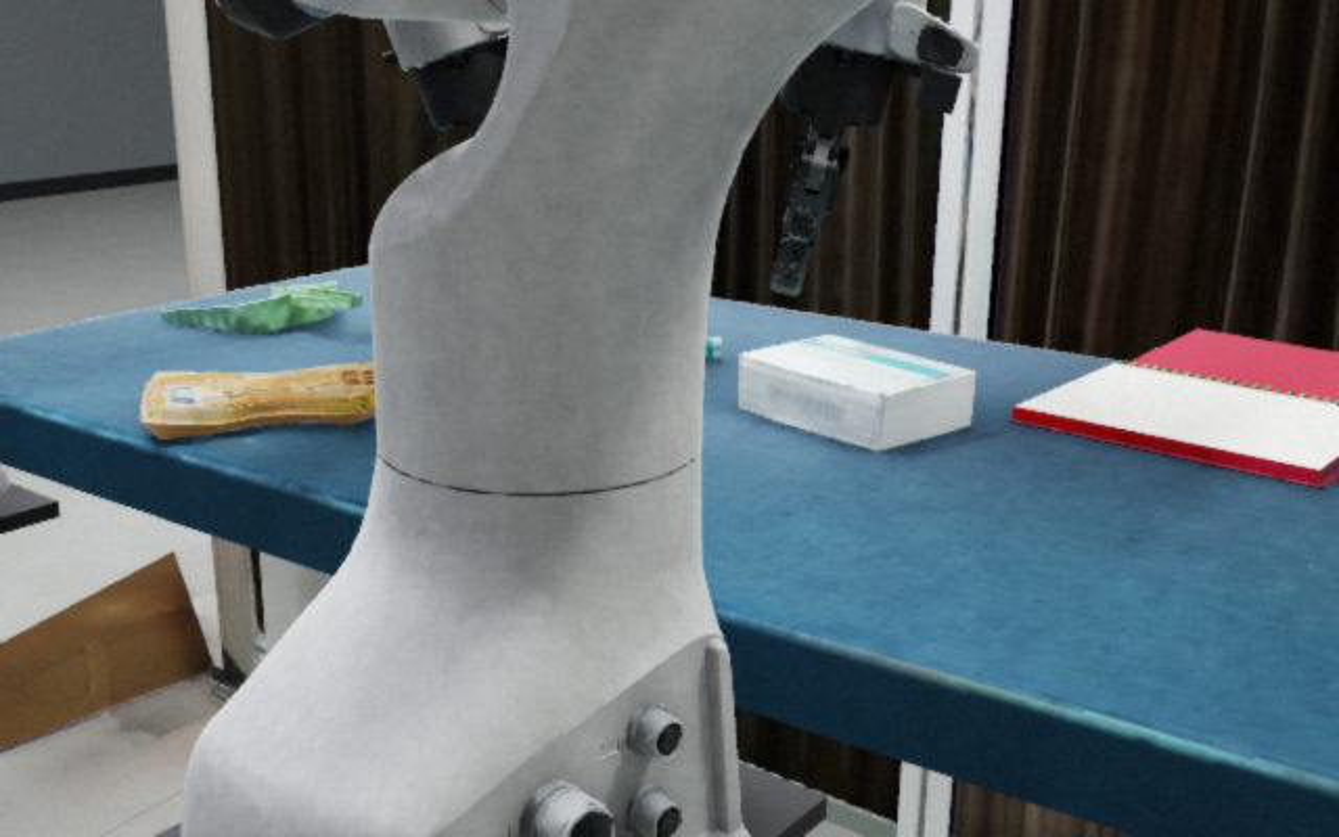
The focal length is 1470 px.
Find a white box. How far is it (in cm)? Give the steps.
Location: (940, 402)
Opposite edges: (738, 364), (970, 422)
Size in pixels = √((970 − 738)² + (422 − 364)²) = 239 px
True size ≈ 16.4 cm
Distance = focal length × true size ÷ size in pixels = 1470 × 16.4 ÷ 239 = 100.9 cm
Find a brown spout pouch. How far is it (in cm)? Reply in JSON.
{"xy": [350, 404], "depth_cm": 98.8}
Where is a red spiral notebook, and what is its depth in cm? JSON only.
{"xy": [1241, 390], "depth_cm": 106.9}
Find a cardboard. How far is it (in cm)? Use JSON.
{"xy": [128, 628], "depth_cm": 237.9}
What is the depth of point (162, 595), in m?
2.507
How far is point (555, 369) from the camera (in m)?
0.439
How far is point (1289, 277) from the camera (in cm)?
141.8
